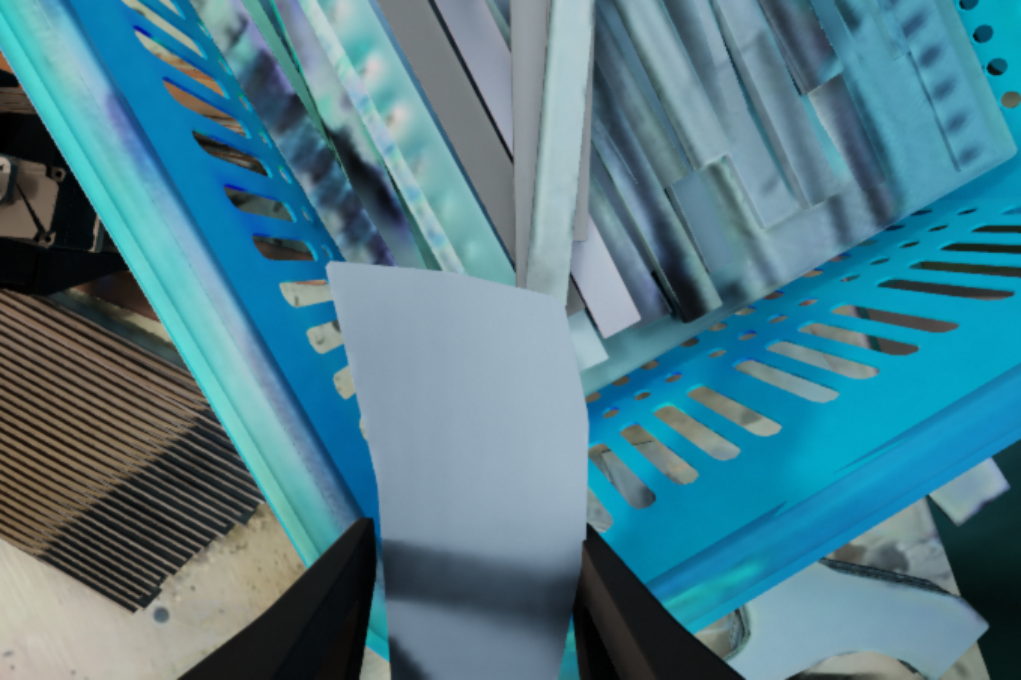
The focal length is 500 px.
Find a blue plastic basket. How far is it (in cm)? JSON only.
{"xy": [905, 418], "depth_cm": 15.9}
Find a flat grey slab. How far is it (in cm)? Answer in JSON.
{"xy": [462, 465], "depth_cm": 9.2}
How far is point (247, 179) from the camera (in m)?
0.18
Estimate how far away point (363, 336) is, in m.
0.09
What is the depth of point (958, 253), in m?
0.23
